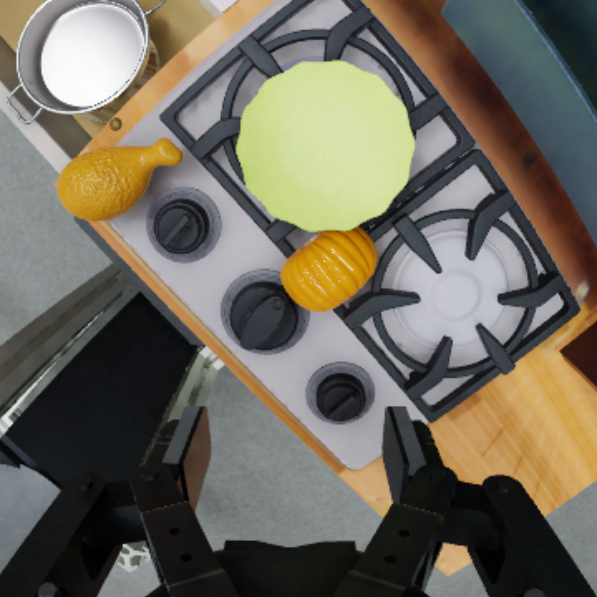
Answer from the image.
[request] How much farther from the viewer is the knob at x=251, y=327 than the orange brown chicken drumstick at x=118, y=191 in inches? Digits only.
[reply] 1.8
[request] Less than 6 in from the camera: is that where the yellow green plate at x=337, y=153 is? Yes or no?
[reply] no
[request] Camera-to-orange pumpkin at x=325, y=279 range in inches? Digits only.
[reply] 11.9
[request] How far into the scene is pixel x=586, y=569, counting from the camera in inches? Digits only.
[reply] 47.5
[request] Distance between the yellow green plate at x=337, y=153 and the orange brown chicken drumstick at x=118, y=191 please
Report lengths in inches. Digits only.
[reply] 5.3
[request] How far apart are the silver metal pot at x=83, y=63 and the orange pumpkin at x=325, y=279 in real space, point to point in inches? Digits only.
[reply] 10.5
